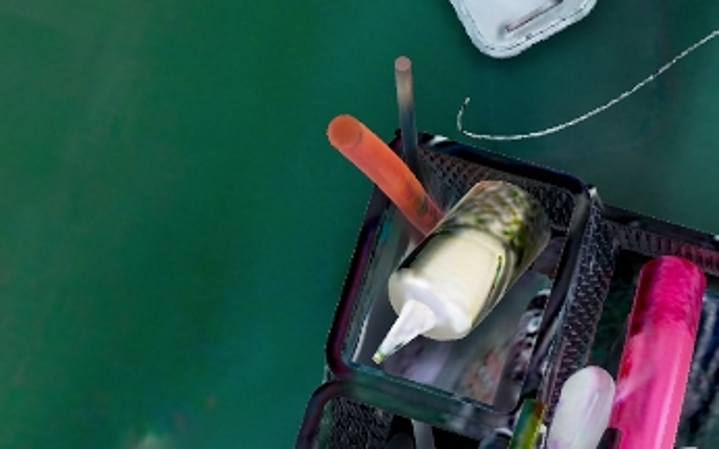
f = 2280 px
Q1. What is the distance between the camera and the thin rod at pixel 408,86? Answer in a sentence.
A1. It's roughly 0.452 m from the lens.

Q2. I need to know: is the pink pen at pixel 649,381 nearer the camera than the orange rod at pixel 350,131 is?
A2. no

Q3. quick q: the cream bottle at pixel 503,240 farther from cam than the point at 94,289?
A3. no

